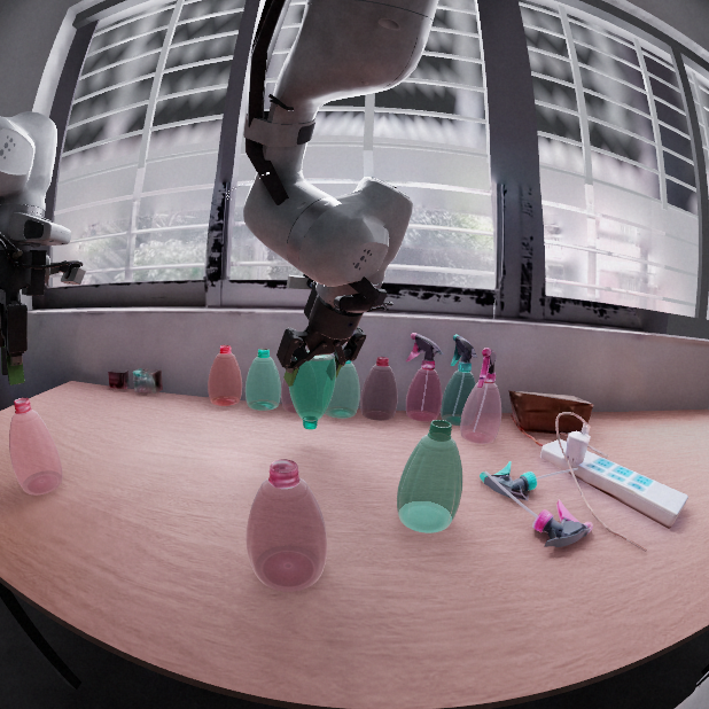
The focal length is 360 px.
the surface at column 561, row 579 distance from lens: 30 centimeters
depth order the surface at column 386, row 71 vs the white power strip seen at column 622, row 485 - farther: The white power strip seen at column 622, row 485
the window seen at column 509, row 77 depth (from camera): 73 centimeters
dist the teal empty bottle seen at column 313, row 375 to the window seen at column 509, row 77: 98 centimeters
